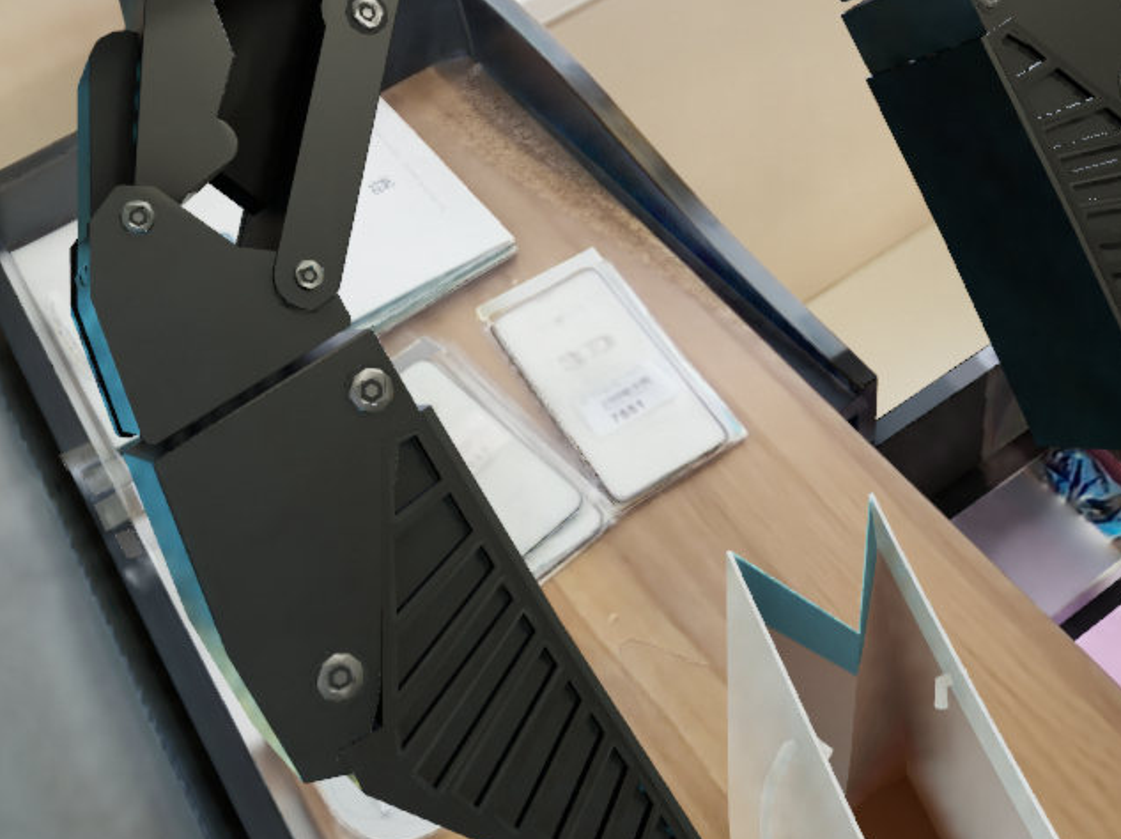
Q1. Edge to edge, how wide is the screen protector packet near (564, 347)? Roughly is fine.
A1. 7 centimetres.

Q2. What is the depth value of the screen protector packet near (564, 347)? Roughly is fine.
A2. 71 centimetres.

